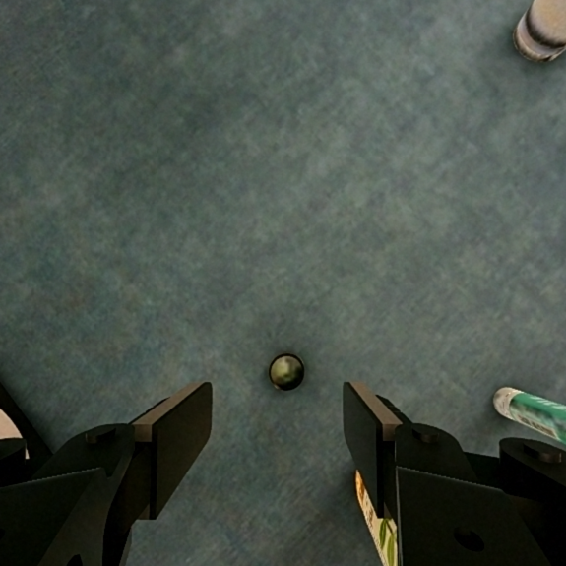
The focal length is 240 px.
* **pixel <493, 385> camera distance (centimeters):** 19.6
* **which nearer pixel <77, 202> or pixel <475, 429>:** pixel <475, 429>
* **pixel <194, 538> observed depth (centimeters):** 18.9
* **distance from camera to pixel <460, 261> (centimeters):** 21.2
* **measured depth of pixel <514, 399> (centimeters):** 17.7
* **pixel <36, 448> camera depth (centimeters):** 19.5
